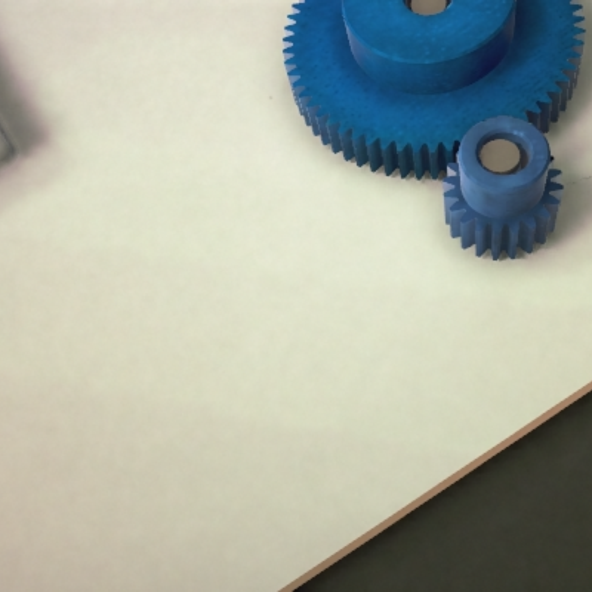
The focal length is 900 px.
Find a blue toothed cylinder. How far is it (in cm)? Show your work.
Position in the image: (512, 200)
Opposite edges: (503, 117), (503, 250)
Span in pixels = 250 - 117 = 133 px
True span ≈ 2.5 cm
Depth = focal length * true span / span in pixels = 900 * 2.5 / 133 = 16.9 cm
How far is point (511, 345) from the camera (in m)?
0.163
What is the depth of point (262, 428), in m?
0.163
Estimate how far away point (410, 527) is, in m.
0.158
